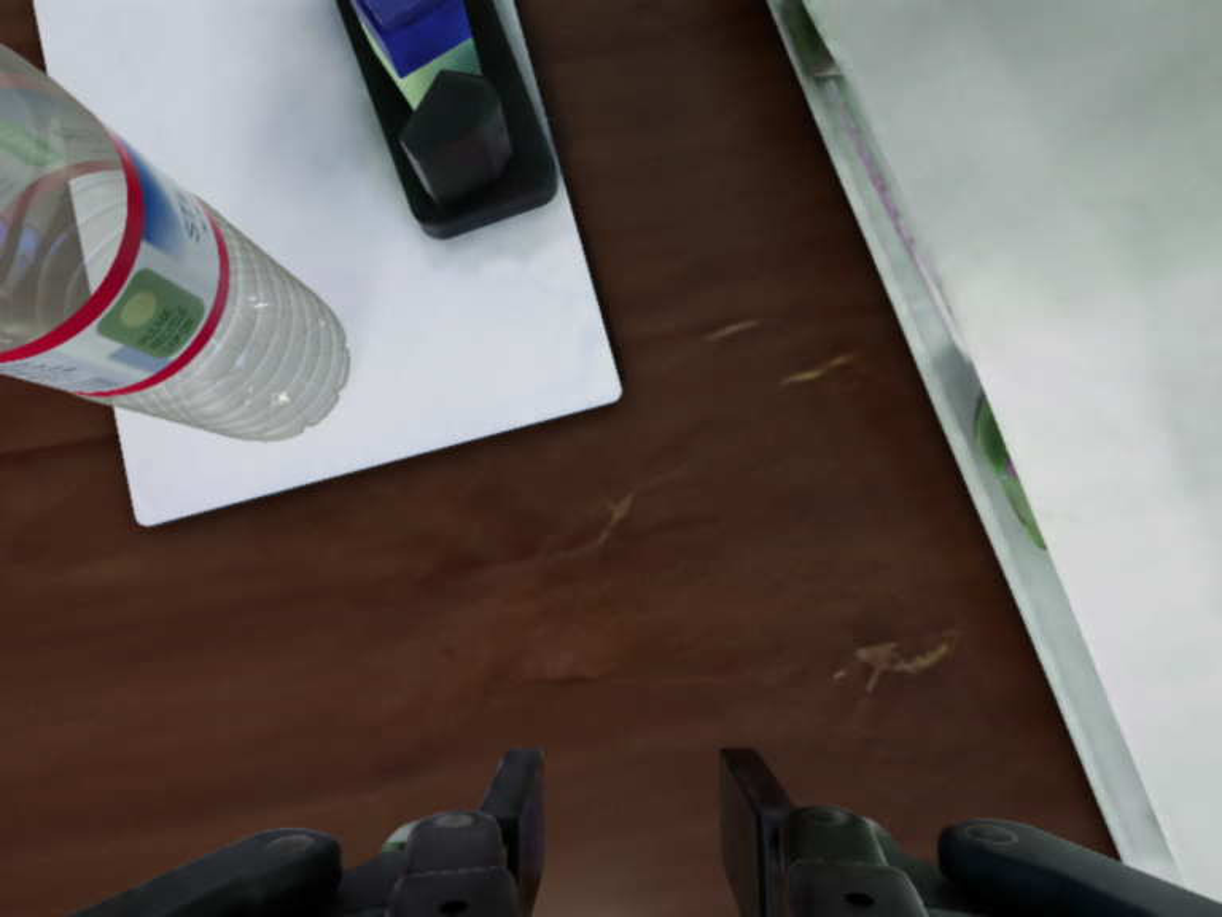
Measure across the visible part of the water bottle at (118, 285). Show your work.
Physical span ≈ 5.8 cm
Edges: (40, 383), (192, 194)
Span in pixels = √((192 − 40)² + (383 − 194)²) = 243 px
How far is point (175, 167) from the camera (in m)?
0.289
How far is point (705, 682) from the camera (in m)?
0.275
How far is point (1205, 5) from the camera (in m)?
0.182
